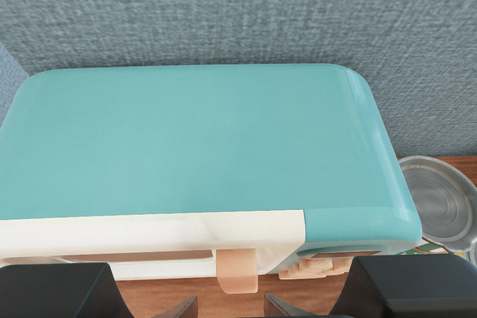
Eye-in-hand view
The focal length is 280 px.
1. teleop check: sideways distance from claw to the point at (x=59, y=161)? Answer in a sentence.
With respect to the gripper tips, the lateral displacement of the point at (x=59, y=161) is 78 millimetres left.
2. How far does the TCP still need to travel forward to reach the level of the point at (x=59, y=161)? Answer in a sentence.
The axial distance from the jaws to the point at (x=59, y=161) is 12 millimetres.
3. Should the gripper go up or down in the onboard camera view so it's aimed squarely at the point at (x=59, y=161)? Answer in a sentence.
In the camera picture, the jaws need to travel toward the point at (x=59, y=161) by going up.
